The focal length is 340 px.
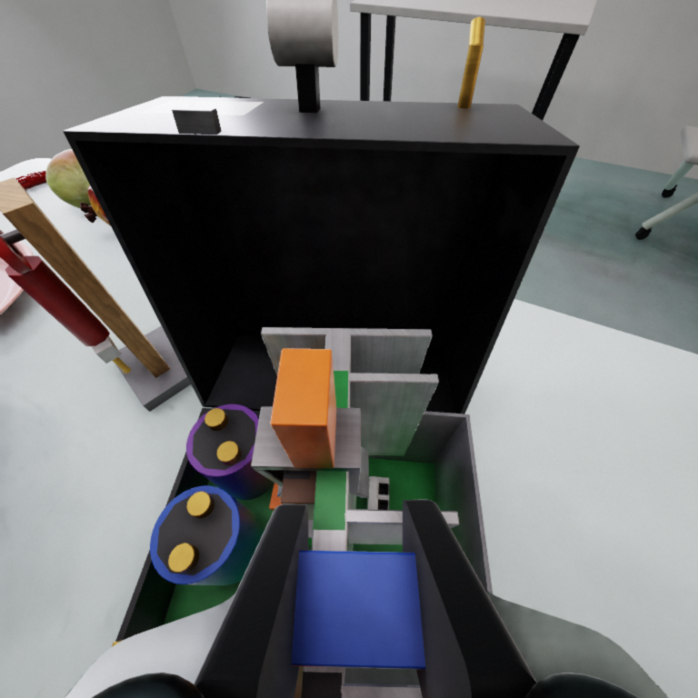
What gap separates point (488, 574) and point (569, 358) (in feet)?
0.80

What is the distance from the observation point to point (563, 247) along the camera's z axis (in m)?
1.55

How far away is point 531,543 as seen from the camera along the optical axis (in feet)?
0.76

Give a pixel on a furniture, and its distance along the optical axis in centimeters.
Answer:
(689, 162), 115.1 centimeters

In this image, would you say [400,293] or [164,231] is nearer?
[164,231]

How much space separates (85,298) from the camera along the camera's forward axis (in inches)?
8.56

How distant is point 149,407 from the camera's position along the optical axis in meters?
0.29

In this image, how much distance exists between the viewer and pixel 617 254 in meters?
1.52

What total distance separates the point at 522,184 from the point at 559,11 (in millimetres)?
1625

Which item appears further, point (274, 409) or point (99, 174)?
point (99, 174)

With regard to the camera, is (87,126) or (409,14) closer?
(87,126)

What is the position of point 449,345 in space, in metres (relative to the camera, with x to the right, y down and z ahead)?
(0.078, -0.002, 0.260)

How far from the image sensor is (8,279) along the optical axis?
385 mm

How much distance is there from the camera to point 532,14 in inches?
44.60

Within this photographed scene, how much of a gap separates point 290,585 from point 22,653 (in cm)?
28.5

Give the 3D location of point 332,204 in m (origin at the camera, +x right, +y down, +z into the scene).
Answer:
(-0.010, -0.087, 0.203)

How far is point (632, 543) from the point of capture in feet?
0.76

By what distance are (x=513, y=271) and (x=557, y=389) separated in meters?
0.20

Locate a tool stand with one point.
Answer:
(156, 379)
